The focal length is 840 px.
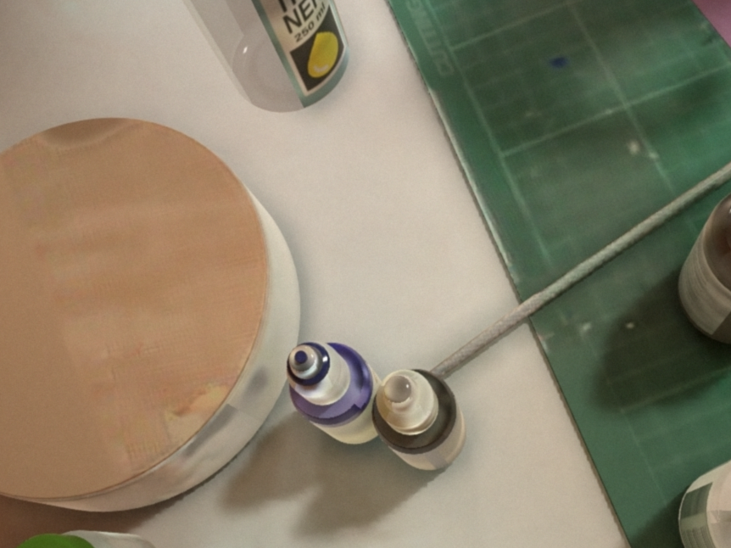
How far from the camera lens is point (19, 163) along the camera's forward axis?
0.972ft

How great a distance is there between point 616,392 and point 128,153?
183mm

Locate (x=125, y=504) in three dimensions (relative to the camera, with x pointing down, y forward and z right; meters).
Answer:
(0.075, 0.277, -0.078)

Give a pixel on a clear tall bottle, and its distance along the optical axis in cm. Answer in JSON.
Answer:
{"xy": [249, 4], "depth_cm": 26.4}

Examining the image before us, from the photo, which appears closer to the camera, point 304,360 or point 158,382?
point 304,360

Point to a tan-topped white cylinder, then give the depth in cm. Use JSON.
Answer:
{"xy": [136, 366], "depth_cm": 26.3}

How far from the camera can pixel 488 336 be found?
28.1 centimetres

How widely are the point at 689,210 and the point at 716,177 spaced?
0.046 feet

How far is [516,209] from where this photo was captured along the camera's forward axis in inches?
11.76

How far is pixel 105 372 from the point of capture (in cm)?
26.4

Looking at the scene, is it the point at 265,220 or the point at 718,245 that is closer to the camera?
the point at 718,245

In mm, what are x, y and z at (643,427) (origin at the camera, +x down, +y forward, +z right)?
(49, 267, 89)

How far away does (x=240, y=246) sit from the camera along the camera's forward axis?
0.270 meters

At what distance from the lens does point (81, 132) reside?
0.296 meters

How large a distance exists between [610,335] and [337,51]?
0.470 feet

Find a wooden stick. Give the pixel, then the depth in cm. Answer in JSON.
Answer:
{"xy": [531, 307], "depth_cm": 28.2}

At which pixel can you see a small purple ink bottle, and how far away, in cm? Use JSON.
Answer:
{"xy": [349, 390], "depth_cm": 23.9}

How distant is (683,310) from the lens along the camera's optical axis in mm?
277

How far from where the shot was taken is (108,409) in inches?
10.25

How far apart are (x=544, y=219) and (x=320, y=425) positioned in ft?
0.364

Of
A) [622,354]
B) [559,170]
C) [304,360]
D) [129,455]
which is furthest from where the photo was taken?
[559,170]
